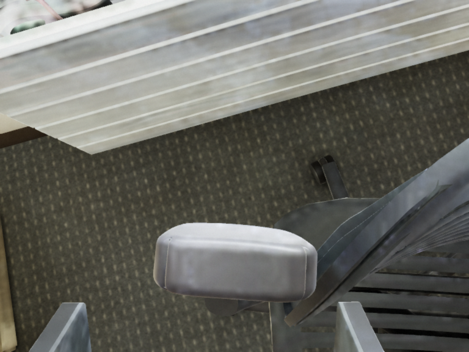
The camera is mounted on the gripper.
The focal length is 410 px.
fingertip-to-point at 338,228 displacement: Right by 5.6 cm, up by 0.6 cm and forward by 5.6 cm.
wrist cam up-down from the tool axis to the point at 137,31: Up by 11.4 cm.
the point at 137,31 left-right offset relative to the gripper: Left by 10.8 cm.
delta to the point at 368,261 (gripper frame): Right by 6.1 cm, up by 0.5 cm and forward by 2.7 cm.
